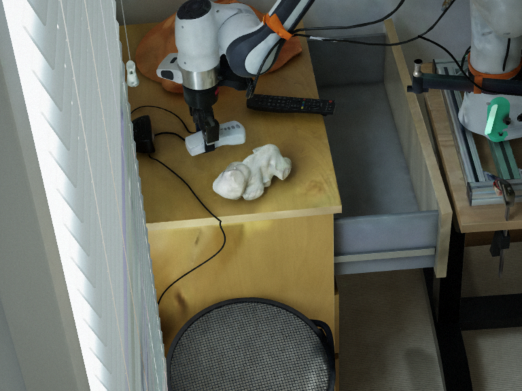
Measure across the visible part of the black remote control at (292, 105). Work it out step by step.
Physical size ~ 21.3 cm
Edge pixels: (246, 101), (334, 109)
Size in pixels = sqrt((334 - 246)**2 + (109 - 101)**2) = 88 px
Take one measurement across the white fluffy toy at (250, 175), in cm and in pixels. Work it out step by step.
Physical size ~ 16.4 cm
Edge pixels: (221, 196), (281, 154)
Size in pixels = sqrt((281 - 221)**2 + (196 - 154)**2) = 73 px
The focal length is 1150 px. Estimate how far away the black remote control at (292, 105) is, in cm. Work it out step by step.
Depth = focal length * physical size / size in pixels = 1150 * 21.3 / 88 = 278.4 cm
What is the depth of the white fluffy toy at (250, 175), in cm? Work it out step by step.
Depth = focal length * physical size / size in pixels = 1150 * 16.4 / 73 = 258.4 cm
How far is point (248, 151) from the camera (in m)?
2.64
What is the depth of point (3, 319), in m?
1.07
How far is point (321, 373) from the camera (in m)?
2.54
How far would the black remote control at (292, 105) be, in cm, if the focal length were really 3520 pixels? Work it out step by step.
Depth = focal length * physical size / size in pixels = 3520 * 21.3 / 88 = 852.0 cm
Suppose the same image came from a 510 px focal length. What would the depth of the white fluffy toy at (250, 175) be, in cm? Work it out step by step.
Depth = focal length * physical size / size in pixels = 510 * 16.4 / 73 = 114.6 cm
